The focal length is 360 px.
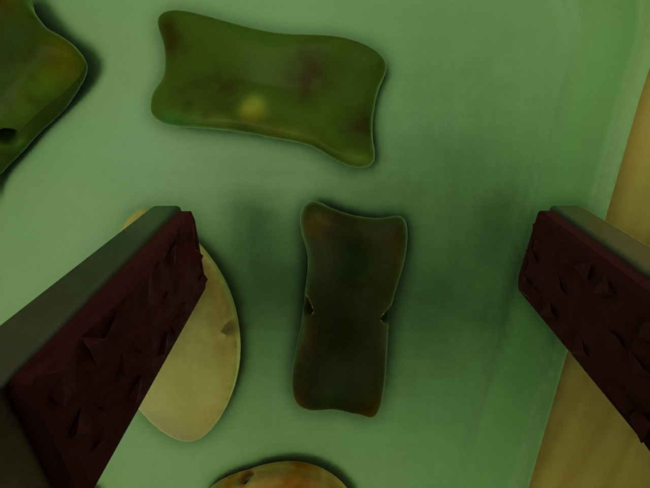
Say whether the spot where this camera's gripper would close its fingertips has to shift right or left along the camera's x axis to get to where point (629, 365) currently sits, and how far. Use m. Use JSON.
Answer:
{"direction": "right", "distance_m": 0.030}

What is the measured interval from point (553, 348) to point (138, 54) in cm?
13.2

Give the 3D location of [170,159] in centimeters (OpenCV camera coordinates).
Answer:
(-4.2, -2.3, 10.0)

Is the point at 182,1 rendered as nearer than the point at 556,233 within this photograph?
No

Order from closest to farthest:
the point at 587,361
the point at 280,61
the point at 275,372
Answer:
the point at 587,361, the point at 280,61, the point at 275,372

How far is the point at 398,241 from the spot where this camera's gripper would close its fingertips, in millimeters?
21

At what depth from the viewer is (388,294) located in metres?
0.091

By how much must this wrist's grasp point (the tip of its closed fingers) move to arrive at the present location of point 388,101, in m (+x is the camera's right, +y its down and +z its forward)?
(0.010, -0.038, 0.026)

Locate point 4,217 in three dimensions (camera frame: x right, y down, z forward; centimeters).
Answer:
(-9.1, -0.7, 10.3)

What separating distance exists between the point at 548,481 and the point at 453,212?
8.9 centimetres

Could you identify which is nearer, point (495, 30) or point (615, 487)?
point (495, 30)

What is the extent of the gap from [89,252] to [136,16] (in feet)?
0.213

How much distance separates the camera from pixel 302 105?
84mm

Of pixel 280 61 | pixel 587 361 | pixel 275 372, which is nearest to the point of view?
pixel 587 361

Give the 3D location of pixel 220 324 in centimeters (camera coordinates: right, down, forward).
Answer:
(-2.8, 2.1, 9.6)

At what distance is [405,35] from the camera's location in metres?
0.092

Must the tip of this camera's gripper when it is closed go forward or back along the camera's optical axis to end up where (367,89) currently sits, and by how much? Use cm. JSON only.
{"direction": "forward", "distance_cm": 1.8}

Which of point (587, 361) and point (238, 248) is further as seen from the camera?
point (238, 248)

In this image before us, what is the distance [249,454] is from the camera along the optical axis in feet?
0.364

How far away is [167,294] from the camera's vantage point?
0.184ft

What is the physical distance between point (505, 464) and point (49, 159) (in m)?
0.152

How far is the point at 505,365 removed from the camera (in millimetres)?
101

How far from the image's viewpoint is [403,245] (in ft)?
0.292

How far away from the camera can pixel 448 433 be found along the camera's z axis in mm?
108

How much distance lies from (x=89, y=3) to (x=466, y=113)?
102 mm

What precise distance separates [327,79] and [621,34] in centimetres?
6.8

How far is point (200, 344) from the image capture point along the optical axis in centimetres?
9.5
